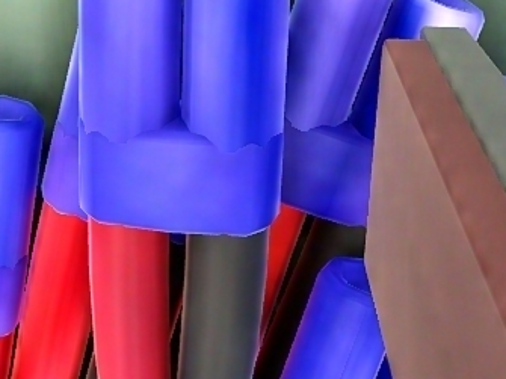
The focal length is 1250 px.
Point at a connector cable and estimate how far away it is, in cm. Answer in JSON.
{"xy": [135, 138], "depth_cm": 11.0}
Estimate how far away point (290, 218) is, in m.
0.124
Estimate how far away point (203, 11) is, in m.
0.106
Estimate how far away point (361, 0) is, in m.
0.116
